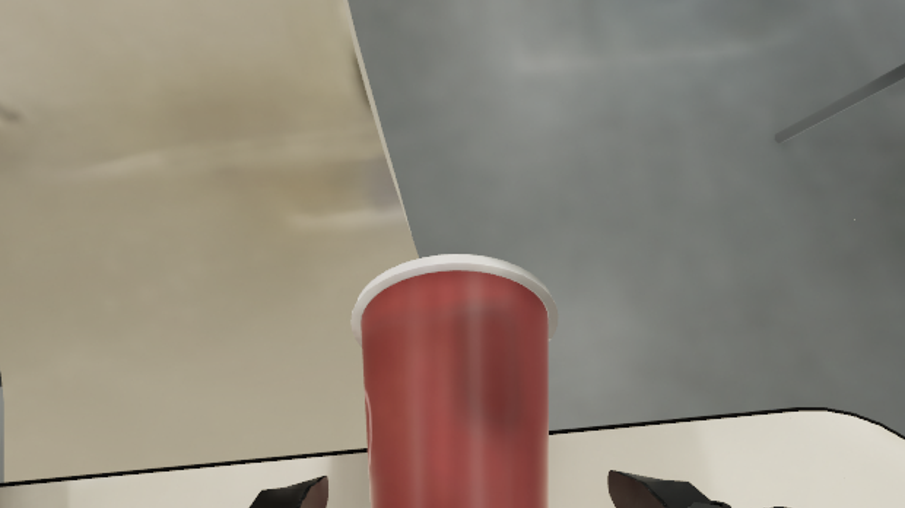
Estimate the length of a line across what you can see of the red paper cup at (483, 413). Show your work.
Real size ~ 7.1 cm
Opposite edges: (364, 413), (548, 413)
Size in the image = 548 - 364 = 184 px
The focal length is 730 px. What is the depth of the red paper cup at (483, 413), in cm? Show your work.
Distance from the camera = focal length * real size / size in the image = 730 * 7.1 / 184 = 28.2 cm
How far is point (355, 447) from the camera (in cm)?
65.3
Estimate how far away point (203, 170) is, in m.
0.584
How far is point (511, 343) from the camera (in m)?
0.279
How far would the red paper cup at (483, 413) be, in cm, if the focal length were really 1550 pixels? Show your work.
Distance from the camera = focal length * real size / size in the image = 1550 * 7.1 / 184 = 59.8 cm
